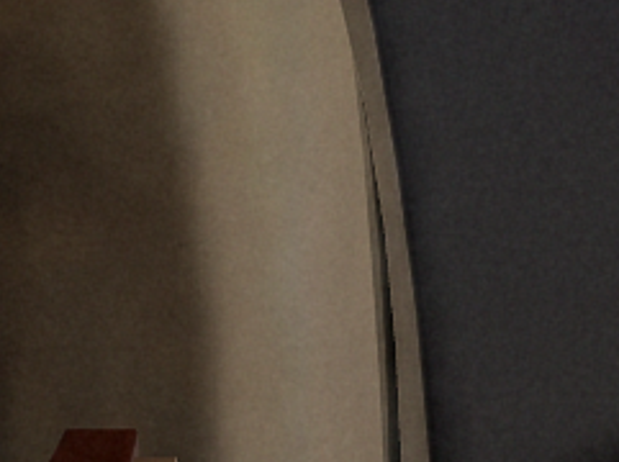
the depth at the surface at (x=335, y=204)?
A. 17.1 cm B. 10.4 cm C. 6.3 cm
A. 17.1 cm

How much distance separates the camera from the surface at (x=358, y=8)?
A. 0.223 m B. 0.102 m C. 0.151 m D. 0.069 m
B. 0.102 m

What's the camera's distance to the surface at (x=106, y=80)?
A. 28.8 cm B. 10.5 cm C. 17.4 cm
C. 17.4 cm

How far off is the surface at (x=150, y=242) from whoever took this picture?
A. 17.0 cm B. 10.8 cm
A. 17.0 cm

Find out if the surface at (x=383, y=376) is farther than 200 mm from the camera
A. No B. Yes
A. No

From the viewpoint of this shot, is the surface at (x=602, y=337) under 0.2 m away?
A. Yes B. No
A. Yes

